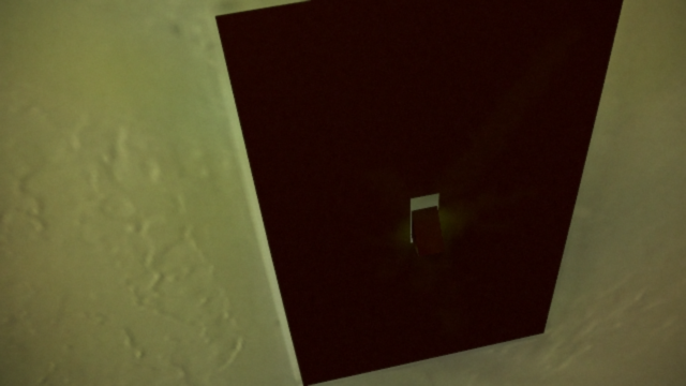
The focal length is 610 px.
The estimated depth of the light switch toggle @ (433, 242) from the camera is 5.9 inches.
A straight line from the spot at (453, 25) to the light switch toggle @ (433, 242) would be 2.2 inches long.
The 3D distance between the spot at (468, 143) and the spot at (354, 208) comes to 1.2 inches.
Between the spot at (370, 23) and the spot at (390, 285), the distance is 3.0 inches.
